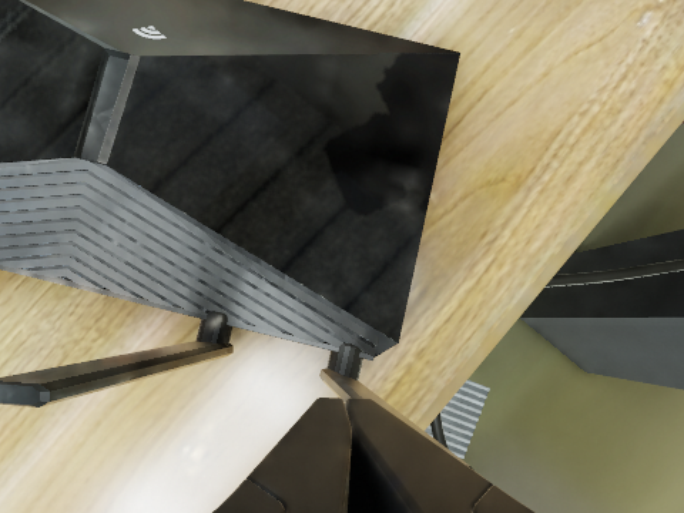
> How far past the fingertips, in the pointing direction, is point (94, 223)?
A) 3.5 centimeters
B) 16.2 centimeters
C) 5.8 centimeters
D) 9.7 centimeters
B)
> Estimate the camera's range to point (19, 346).
A) 16.9 centimeters
B) 29.6 centimeters
B)
> Along the viewing direction, how far away is point (476, 183)?
A) 30.5 centimeters
B) 19.5 centimeters
A)
> How far left or right of the fingertips is point (19, 346)?
A) 12.2 centimeters to the right
B) 12.2 centimeters to the left
B)
